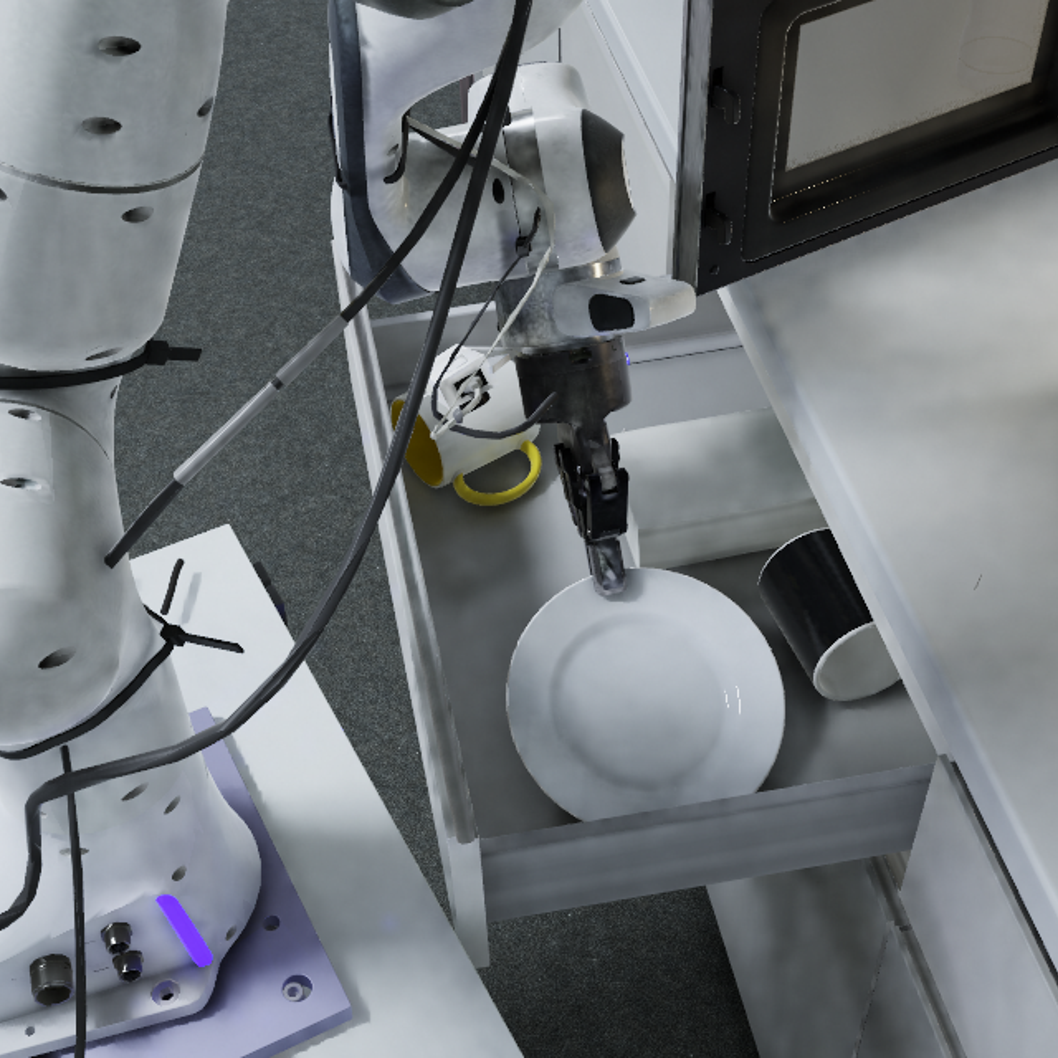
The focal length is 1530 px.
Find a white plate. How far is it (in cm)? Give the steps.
Pixel: (615, 696)
Endpoints: (507, 711), (778, 666)
Span in the image = sqrt((778 - 507)^2 + (711 - 666)^2) = 275 px
Real span: about 18.8 cm
Depth = focal length * real span / span in the image = 1530 * 18.8 / 275 = 104.6 cm
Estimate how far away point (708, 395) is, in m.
1.316
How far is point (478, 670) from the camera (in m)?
1.127
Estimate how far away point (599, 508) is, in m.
1.015
